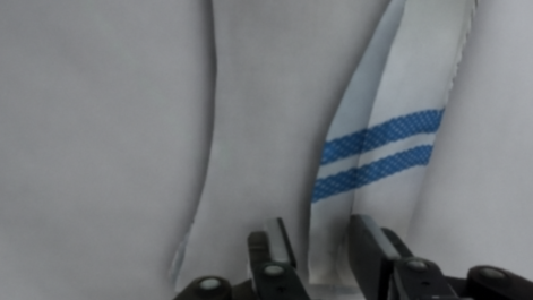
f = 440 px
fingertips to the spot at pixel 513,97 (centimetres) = 10.3
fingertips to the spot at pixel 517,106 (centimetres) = 10.3
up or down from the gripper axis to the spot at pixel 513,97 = up
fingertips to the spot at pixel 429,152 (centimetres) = 5.9
